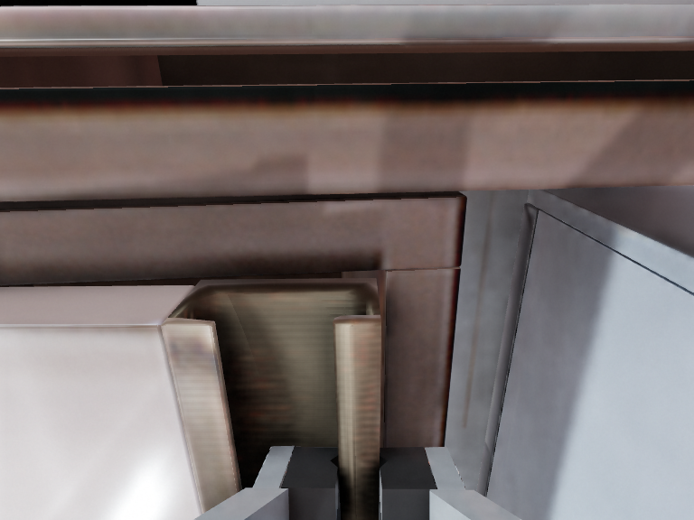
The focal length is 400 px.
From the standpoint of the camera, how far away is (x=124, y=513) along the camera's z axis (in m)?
0.084

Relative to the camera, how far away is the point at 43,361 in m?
0.070

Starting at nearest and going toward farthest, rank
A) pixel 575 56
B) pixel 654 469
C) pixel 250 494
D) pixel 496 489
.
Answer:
pixel 250 494 < pixel 654 469 < pixel 575 56 < pixel 496 489

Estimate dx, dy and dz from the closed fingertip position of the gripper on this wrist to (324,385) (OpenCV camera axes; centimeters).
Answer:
(-0.7, -2.1, -0.4)

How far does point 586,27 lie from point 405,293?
58 mm

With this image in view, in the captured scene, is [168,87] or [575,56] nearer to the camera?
[168,87]

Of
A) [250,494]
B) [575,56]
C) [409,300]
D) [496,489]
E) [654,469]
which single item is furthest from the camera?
[496,489]

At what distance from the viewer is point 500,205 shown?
0.434 meters

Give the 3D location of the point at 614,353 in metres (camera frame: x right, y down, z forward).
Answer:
(0.191, 0.067, 0.284)

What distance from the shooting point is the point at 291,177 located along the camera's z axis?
0.244ft

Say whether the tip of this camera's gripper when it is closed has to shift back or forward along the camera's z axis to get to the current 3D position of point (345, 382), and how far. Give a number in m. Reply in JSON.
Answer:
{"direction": "back", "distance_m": 0.019}

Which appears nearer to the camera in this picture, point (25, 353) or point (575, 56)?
point (25, 353)

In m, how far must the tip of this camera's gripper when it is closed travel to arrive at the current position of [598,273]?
0.285

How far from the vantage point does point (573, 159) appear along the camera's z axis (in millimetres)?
76

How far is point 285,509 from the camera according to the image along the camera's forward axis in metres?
0.068

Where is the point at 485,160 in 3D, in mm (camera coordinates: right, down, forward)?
(26, -19, 75)

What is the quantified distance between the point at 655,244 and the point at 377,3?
261 mm

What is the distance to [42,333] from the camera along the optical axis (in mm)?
68

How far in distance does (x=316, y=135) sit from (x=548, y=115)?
42 millimetres

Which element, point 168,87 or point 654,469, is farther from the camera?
point 654,469

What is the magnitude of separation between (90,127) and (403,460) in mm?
84

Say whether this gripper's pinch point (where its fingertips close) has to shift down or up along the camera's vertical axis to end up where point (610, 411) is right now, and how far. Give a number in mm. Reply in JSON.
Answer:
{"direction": "down", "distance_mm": 63}

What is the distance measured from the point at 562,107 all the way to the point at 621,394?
0.283 meters

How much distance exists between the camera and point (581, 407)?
0.324m

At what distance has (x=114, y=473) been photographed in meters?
0.079

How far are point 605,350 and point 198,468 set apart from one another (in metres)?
0.309

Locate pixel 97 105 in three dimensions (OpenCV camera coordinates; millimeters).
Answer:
(-43, -27, 68)
